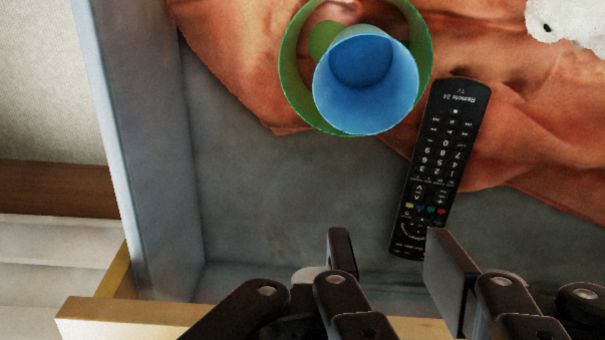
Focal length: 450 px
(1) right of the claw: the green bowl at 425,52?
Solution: Yep
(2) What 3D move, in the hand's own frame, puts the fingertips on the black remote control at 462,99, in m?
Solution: Right: 0.108 m; up: 0.028 m; forward: 0.248 m
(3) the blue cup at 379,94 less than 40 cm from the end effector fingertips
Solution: Yep
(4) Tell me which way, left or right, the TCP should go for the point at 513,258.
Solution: Right
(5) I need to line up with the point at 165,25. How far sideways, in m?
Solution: Left: 0.150 m
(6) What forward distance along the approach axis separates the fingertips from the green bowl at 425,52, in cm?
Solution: ~22.6 cm
